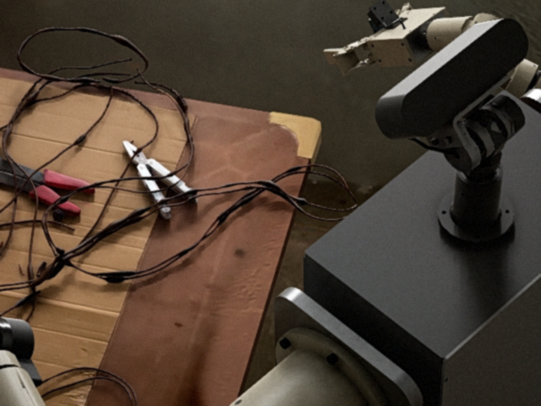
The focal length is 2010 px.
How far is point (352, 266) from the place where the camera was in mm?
1852

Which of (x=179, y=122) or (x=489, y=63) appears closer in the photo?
(x=489, y=63)

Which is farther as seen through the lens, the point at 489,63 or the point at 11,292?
the point at 11,292

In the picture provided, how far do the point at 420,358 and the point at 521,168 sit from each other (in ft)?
0.75

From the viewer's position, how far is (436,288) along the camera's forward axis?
1.83 metres

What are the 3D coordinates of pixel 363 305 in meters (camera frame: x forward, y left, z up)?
(1.838, -0.085, -0.094)

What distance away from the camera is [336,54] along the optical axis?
263.9cm

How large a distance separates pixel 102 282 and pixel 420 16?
0.54m

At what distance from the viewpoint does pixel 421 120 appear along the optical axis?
1.74 metres

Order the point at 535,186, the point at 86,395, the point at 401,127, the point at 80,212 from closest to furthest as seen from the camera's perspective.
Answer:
the point at 401,127
the point at 535,186
the point at 86,395
the point at 80,212

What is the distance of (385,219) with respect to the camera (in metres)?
1.89

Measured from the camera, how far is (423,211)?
1892 millimetres

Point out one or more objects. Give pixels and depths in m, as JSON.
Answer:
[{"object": "brown wire", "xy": [82, 139], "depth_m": 2.782}]

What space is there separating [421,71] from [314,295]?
0.26 m

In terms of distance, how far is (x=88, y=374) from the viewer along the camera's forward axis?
8.338 ft

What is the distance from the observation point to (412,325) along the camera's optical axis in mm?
1808

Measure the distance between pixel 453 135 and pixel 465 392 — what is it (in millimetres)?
259

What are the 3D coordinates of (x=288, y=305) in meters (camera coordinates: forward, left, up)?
(1.859, -0.017, -0.095)
